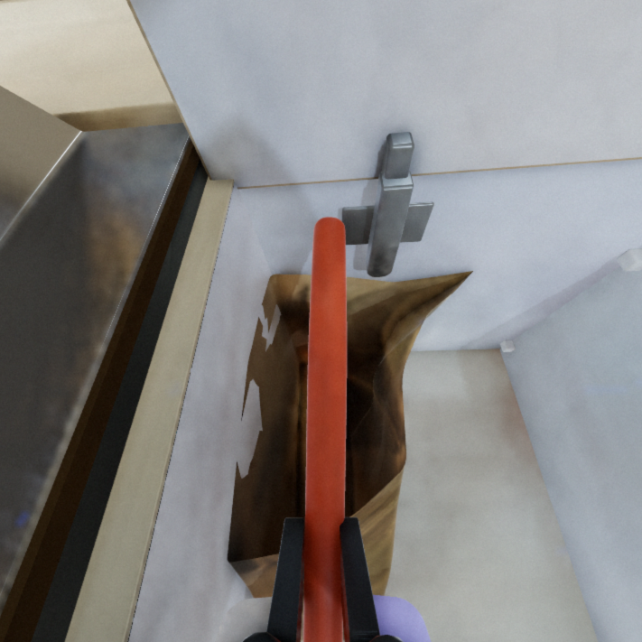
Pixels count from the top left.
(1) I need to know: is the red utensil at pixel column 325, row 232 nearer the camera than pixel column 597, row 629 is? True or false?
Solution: True
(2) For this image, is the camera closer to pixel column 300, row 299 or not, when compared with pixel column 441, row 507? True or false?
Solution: True
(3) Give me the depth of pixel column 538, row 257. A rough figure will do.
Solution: 21 centimetres
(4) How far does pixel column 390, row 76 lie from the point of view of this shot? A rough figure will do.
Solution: 11 centimetres
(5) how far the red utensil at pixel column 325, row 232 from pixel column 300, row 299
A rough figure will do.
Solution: 13 centimetres
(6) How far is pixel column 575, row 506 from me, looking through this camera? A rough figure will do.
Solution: 27 centimetres
